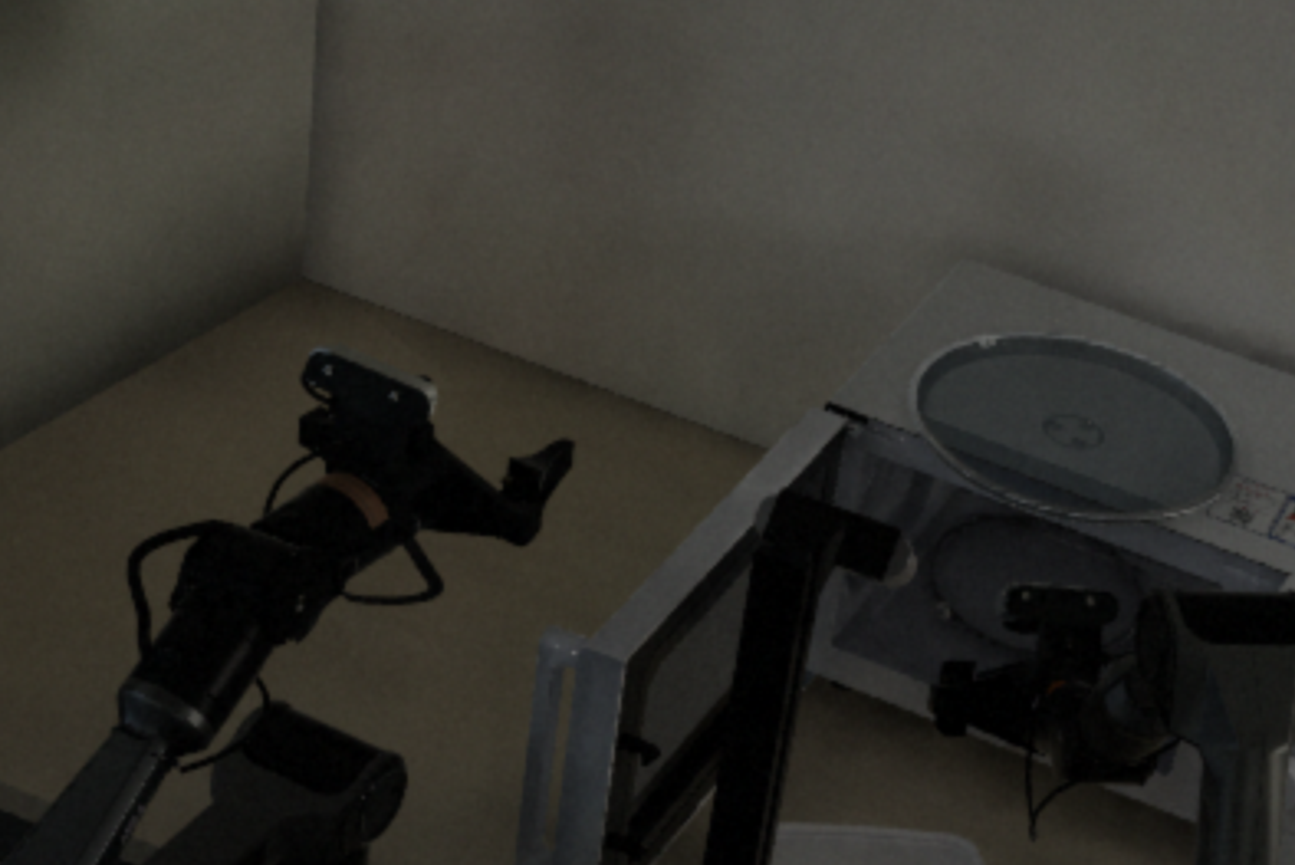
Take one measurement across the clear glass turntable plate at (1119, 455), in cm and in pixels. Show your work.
Actual size ≈ 24.2 cm
Opposite edges: (911, 387), (1238, 469)
Size in the image = sqrt((1238 - 911)^2 + (469 - 387)^2) = 337 px
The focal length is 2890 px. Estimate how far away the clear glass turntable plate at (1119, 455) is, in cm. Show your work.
Depth = focal length * actual size / size in the image = 2890 * 24.2 / 337 = 207.5 cm
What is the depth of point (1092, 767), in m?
1.888
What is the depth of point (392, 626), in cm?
217.2
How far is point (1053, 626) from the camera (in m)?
2.001
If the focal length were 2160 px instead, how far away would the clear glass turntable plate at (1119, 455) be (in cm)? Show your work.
Depth = focal length * actual size / size in the image = 2160 * 24.2 / 337 = 155.1 cm
